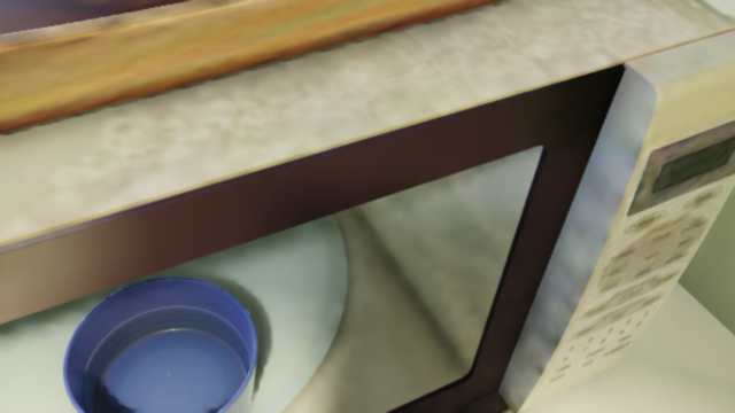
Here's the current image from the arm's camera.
(1) how far away is the spot at pixel (279, 246) from the camera in this shot
Solution: Looking through the camera, the spot at pixel (279, 246) is about 54 cm away.
(2) Between the spot at pixel (85, 349) and the spot at pixel (85, 187), which is nearer the lens?
Solution: Weighing the spot at pixel (85, 187) against the spot at pixel (85, 349) for camera distance, the nearer is the spot at pixel (85, 187).
(3) How far is the spot at pixel (85, 349) to the spot at pixel (279, 246)?
Solution: Measured point to point, the spot at pixel (85, 349) and the spot at pixel (279, 246) are 16 cm apart.
(4) Quick one: depth of the spot at pixel (572, 181)?
Solution: The spot at pixel (572, 181) has a depth from the camera of 36 cm.
(5) Tell me: the spot at pixel (662, 207) or the spot at pixel (699, 254), which is nearer the camera?
Solution: Of the spot at pixel (662, 207) and the spot at pixel (699, 254), the one in front from the camera's view is the spot at pixel (662, 207).
(6) How far from the camera would you say the spot at pixel (61, 125) is?
Solution: The spot at pixel (61, 125) lies at roughly 26 cm from the camera.
